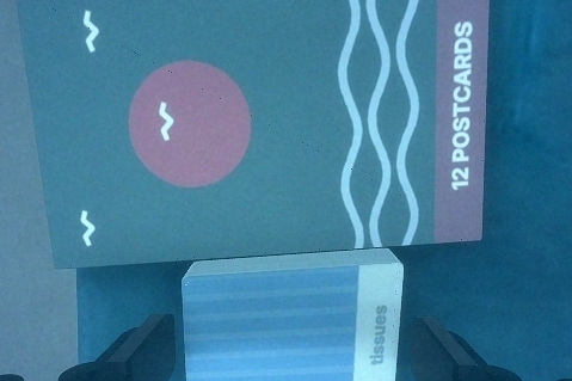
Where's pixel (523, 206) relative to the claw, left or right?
Right for pixel (523, 206).

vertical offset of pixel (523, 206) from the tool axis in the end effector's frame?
Target offset 4.6 cm up.

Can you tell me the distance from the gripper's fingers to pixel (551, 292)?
I estimate 11.2 cm.

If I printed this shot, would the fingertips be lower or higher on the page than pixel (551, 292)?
In the shot, the fingertips appear lower than pixel (551, 292).

